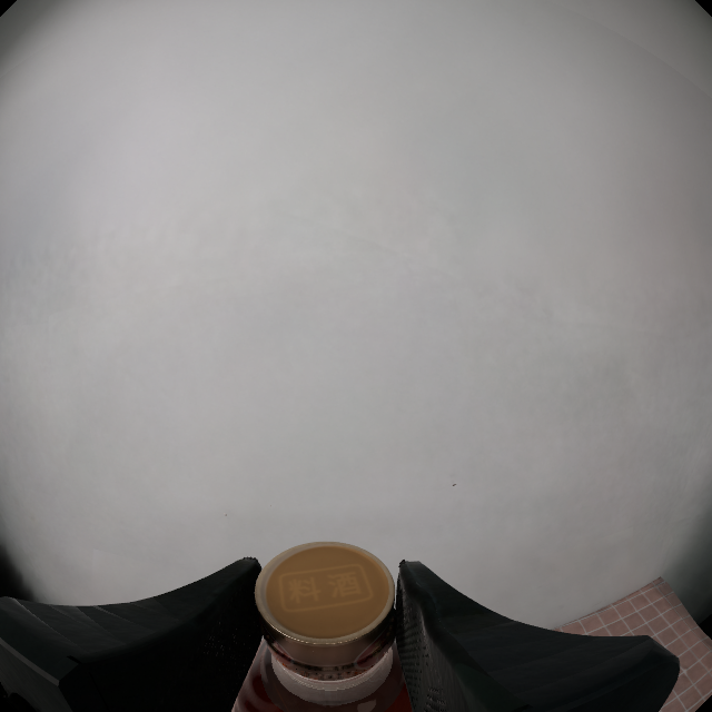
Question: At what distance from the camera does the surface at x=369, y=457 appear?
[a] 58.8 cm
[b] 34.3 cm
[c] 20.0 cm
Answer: b

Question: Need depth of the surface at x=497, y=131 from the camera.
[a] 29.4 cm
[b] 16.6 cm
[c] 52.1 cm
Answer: a

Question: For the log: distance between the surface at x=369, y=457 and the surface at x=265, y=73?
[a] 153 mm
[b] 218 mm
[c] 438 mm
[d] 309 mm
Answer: c

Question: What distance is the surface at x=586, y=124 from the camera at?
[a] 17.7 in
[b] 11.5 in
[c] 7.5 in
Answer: b

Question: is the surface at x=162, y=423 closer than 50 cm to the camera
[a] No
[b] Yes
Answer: b

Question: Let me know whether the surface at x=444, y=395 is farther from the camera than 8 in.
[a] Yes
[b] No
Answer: a

